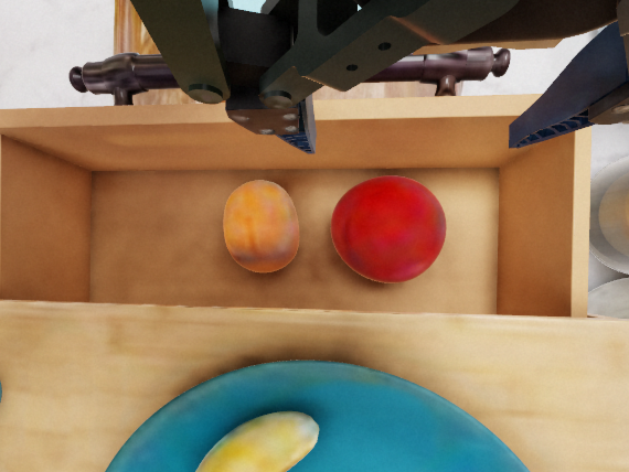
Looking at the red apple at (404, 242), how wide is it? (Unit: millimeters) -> 81 mm
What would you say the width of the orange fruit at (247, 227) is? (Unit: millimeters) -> 59 mm
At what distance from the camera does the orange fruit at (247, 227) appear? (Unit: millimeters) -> 256 mm
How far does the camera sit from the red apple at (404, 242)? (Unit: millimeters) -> 234 mm
